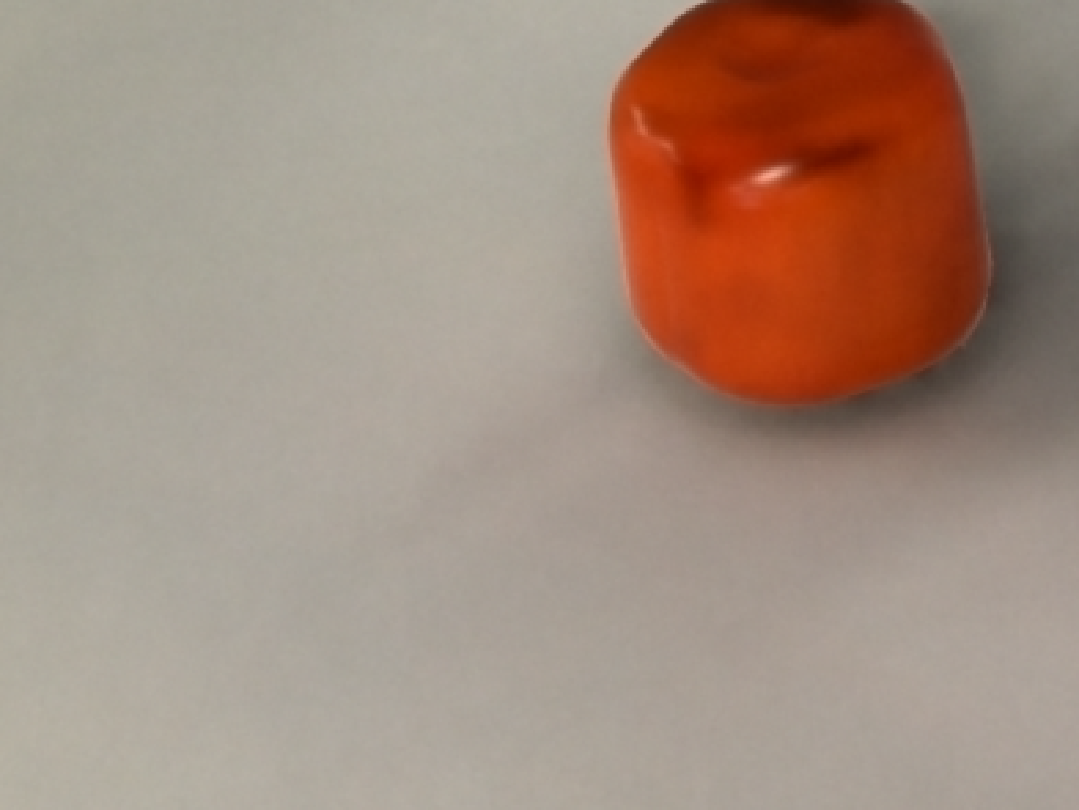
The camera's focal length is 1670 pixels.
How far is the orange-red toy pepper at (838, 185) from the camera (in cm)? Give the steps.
True size ≈ 4.9 cm
Edges: (618, 222), (974, 163)
Apparent size = sqrt((974 - 618)^2 + (222 - 163)^2) = 361 px
Distance = focal length * true size / apparent size = 1670 * 4.9 / 361 = 22.7 cm
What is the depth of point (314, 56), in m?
0.373
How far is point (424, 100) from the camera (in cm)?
34.4
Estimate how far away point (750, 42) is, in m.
0.236
